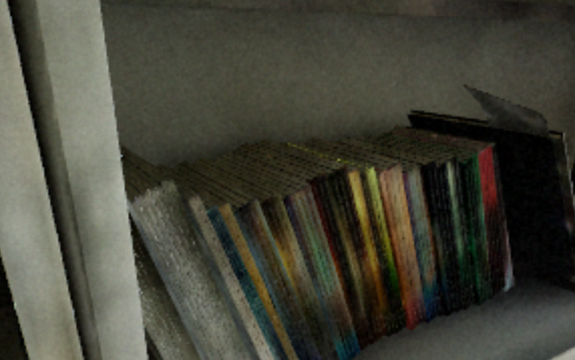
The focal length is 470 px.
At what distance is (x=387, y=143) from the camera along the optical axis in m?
0.626

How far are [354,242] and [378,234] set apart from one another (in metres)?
0.036

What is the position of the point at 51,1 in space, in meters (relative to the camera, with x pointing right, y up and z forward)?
(-0.073, 0.053, 0.156)

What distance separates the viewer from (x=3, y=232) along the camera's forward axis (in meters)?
0.160

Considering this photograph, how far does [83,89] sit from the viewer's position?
0.165m

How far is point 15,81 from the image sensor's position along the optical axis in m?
0.155

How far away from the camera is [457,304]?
62.9 centimetres

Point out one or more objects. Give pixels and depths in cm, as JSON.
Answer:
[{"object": "magazine issues", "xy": [256, 155], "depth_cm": 52.2}, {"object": "black leaning book", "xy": [527, 202], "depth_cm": 62.9}]

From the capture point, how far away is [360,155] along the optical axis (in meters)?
0.536

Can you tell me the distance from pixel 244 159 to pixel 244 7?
0.489 feet

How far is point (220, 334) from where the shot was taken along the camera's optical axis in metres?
0.398

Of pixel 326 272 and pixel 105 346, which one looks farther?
pixel 326 272

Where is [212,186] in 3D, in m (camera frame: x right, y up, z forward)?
(-0.069, -0.009, 0.429)

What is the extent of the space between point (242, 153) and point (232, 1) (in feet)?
0.488

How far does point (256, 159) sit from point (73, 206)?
34.5 centimetres

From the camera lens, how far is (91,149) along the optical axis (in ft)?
0.557
